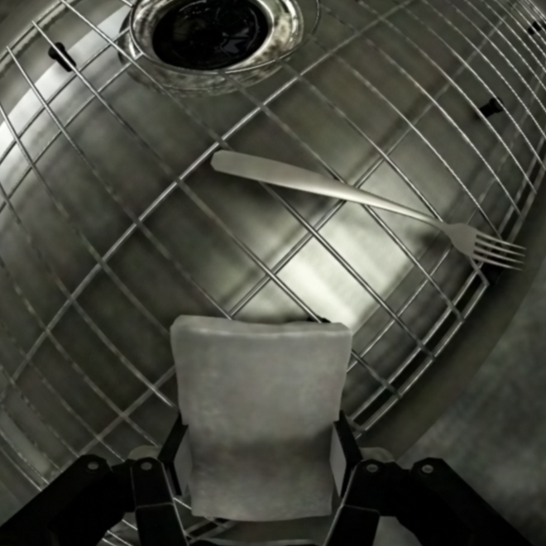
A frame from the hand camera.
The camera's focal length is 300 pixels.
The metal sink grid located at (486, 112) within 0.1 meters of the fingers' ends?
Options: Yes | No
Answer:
No
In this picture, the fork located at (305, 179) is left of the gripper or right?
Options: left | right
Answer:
right
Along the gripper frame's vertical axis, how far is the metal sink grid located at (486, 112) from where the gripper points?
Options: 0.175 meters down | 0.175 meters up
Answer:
0.175 meters up
